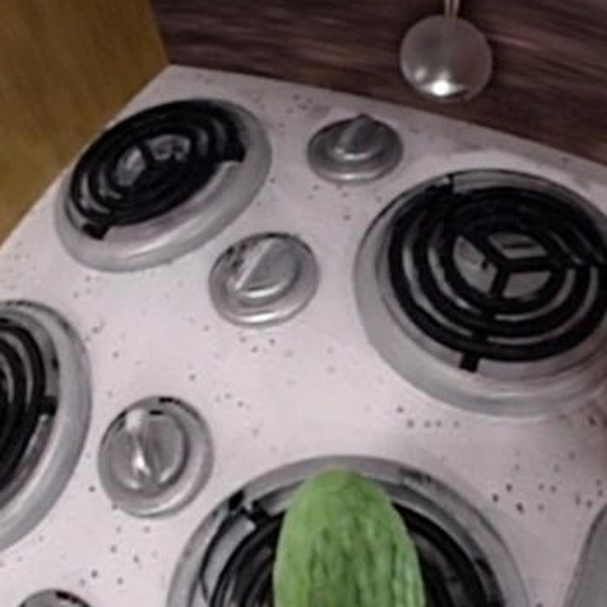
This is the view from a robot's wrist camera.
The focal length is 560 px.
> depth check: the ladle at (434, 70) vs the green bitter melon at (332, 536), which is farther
The ladle lies farther out.
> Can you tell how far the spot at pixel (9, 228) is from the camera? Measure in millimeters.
Approximately 313 millimeters.
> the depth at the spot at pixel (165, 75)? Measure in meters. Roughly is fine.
Somewhere near 0.38 meters.
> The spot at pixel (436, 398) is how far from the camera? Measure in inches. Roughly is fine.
Looks like 8 inches.
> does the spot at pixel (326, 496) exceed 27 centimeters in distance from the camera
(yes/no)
no
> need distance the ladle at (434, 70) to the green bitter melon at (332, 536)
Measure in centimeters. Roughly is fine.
It comes to 24 centimeters.
